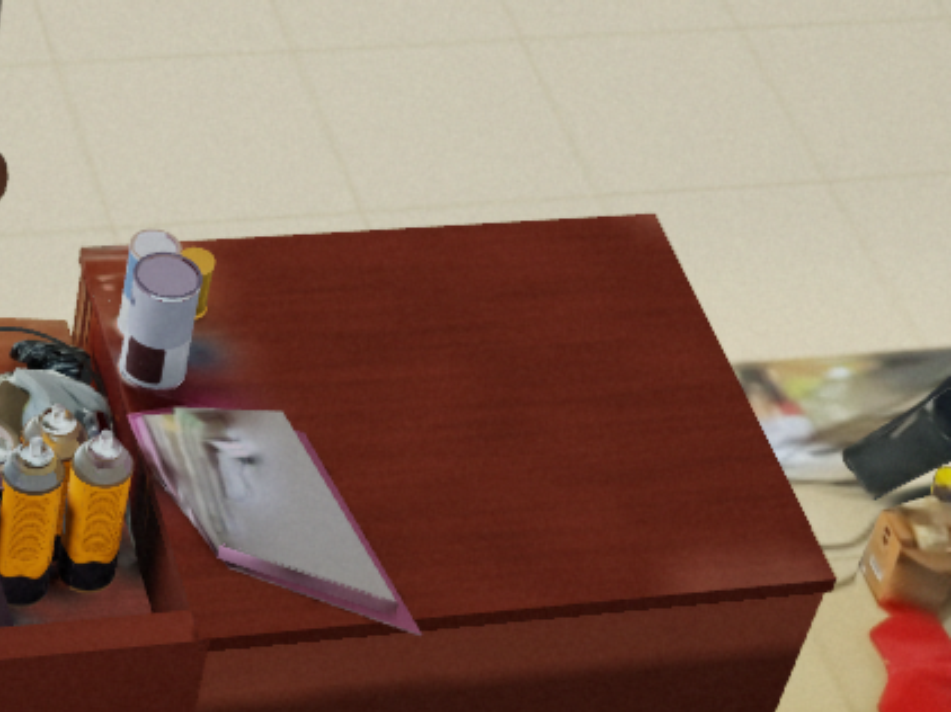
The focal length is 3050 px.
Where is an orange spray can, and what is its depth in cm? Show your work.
Position in the image: (95, 492)
Edges: (65, 507), (123, 515)
Size in pixels = √((123 - 65)² + (515 - 507)²) = 59 px
Real size ≈ 6.0 cm
Depth = focal length · real size / size in pixels = 3050 · 6.0 / 59 = 310.2 cm
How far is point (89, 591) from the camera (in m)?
3.199
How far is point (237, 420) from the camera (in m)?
3.167
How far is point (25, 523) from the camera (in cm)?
308.3
